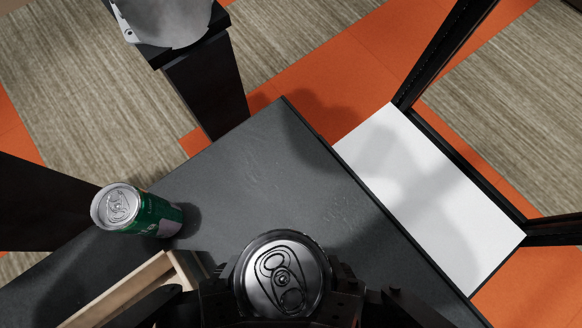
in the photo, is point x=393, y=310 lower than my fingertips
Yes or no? Yes.
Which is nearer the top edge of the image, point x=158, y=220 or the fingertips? Point x=158, y=220 is closer to the top edge than the fingertips.
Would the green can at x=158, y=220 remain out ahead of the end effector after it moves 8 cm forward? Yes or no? Yes
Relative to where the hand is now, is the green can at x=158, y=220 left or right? That's left.
